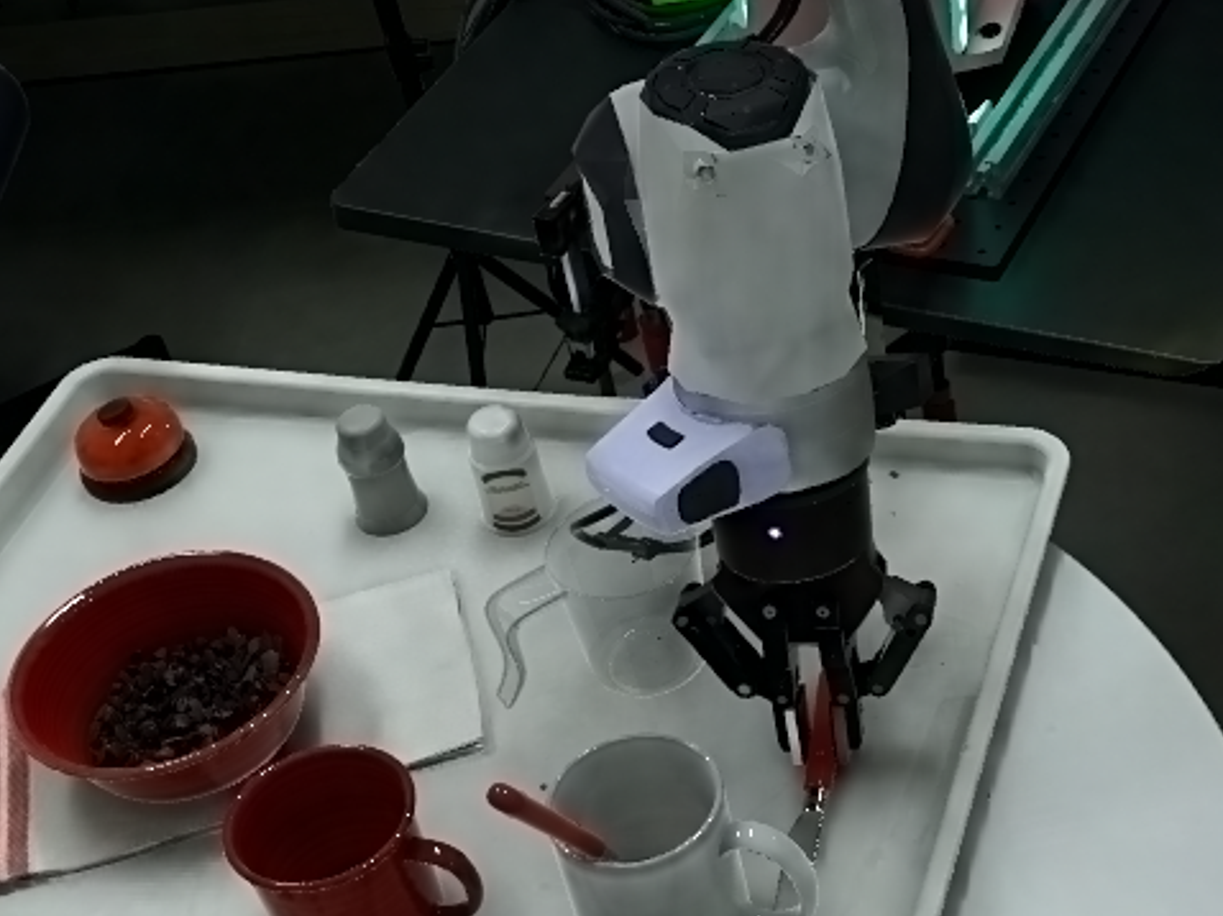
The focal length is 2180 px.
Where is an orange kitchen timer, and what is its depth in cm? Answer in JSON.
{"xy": [124, 451], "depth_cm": 130.6}
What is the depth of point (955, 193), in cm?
101.1
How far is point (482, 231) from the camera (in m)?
1.374
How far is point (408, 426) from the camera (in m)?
1.339
